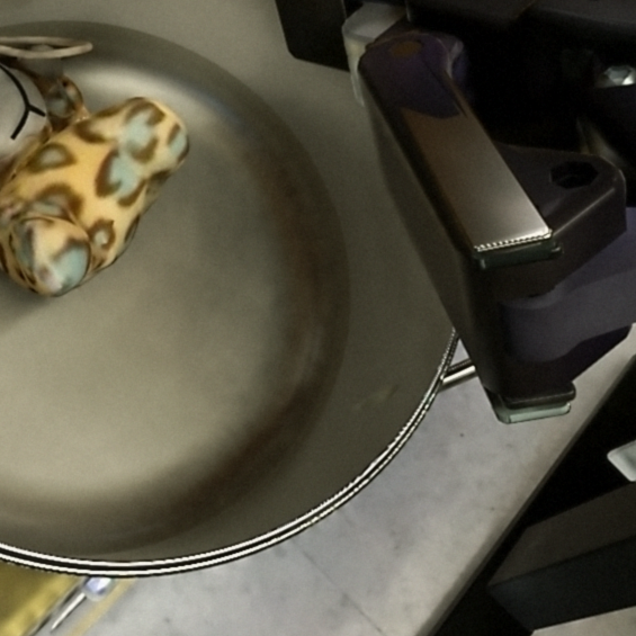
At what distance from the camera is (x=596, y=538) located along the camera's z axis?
86.8 cm

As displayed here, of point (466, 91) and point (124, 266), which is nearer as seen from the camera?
point (466, 91)

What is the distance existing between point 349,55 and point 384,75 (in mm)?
29

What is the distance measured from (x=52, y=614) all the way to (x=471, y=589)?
0.755 metres

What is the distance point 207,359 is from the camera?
0.236 meters

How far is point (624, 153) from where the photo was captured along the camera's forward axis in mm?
144

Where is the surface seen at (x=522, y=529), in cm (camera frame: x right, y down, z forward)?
(19.5, 19.9, 106.5)

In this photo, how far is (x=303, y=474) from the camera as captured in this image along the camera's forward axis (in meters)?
0.202

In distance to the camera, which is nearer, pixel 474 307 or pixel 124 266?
pixel 474 307

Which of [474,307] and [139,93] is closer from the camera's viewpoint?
[474,307]

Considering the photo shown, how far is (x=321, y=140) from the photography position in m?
0.236

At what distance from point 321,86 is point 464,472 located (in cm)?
92.0

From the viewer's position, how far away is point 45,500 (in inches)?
8.46

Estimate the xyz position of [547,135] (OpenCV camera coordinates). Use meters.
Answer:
(0.038, -0.030, 0.171)

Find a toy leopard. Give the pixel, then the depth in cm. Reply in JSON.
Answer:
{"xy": [12, 116], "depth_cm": 19.6}

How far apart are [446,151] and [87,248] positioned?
0.085 metres

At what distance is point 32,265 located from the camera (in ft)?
0.622

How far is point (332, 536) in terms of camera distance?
1.047m
